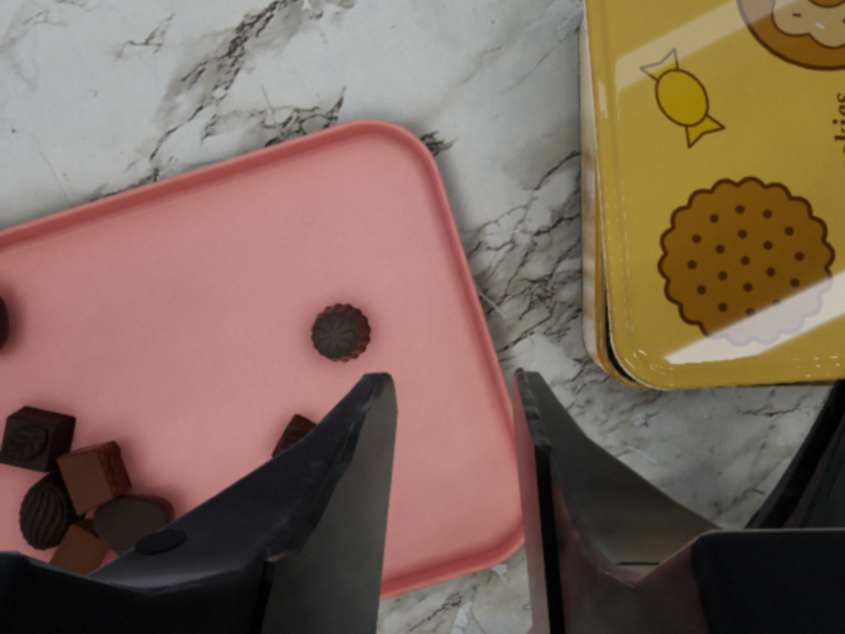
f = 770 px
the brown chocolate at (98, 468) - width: 0.029 meters
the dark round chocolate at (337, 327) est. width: 0.028 meters
